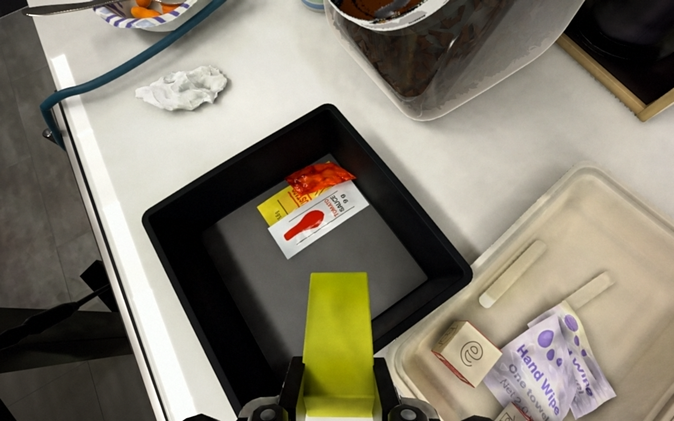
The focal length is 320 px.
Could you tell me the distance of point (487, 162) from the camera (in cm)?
29.0

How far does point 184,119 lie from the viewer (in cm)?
32.4

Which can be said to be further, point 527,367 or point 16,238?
point 16,238

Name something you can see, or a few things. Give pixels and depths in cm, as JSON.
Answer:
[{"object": "wooden stick", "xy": [518, 264], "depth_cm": 25.5}, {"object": "crumpled white napkin", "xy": [205, 81], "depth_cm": 32.7}, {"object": "yellow block", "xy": [333, 302], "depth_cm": 15.3}]

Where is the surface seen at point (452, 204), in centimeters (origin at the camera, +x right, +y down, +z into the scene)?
(10.1, -0.5, 27.9)

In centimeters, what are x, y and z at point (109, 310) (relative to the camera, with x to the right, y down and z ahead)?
(-79.5, 35.0, 111.4)

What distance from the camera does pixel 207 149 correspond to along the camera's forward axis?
1.022ft

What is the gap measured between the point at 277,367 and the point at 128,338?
0.558ft

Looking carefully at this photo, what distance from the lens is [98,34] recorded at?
370 millimetres

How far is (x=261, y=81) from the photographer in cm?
33.5

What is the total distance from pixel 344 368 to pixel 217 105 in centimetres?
29.1

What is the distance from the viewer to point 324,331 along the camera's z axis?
14.3 cm

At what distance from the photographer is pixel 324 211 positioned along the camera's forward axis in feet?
0.904

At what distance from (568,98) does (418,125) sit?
0.146 metres

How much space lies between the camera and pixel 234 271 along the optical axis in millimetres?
268

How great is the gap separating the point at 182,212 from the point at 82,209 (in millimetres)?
1324

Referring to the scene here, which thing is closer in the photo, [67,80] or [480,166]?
[480,166]

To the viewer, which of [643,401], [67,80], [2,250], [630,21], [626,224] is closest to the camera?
[643,401]
